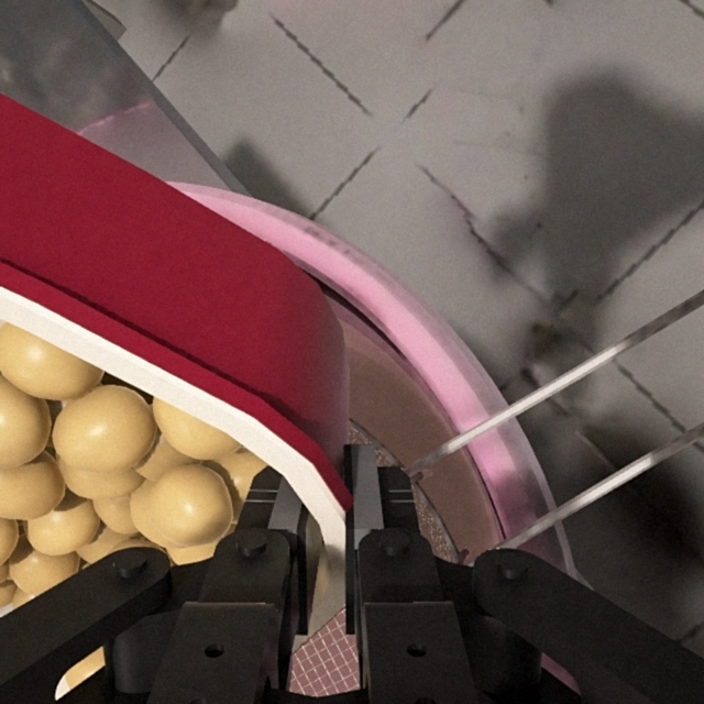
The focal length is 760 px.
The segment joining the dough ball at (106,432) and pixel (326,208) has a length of 1105 mm.
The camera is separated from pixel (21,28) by 510 mm.
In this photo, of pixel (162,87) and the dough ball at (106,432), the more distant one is pixel (162,87).
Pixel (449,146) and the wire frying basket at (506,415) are 1019 mm apart.
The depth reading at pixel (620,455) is 1084 mm.
